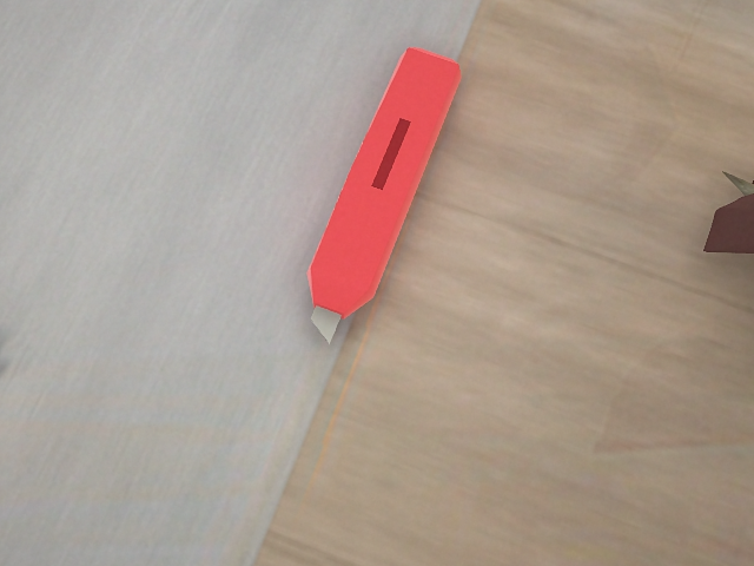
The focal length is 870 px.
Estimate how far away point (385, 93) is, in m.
0.381
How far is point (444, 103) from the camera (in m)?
0.381
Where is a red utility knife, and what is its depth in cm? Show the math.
Pixel: (417, 119)
Endpoints: (345, 182), (408, 209)
Span in pixels = sqrt((408 - 345)^2 + (209 - 182)^2) = 69 px
Actual span ≈ 2.9 cm
Distance = focal length * actual span / span in pixels = 870 * 2.9 / 69 = 36.6 cm
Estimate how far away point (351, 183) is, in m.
0.364
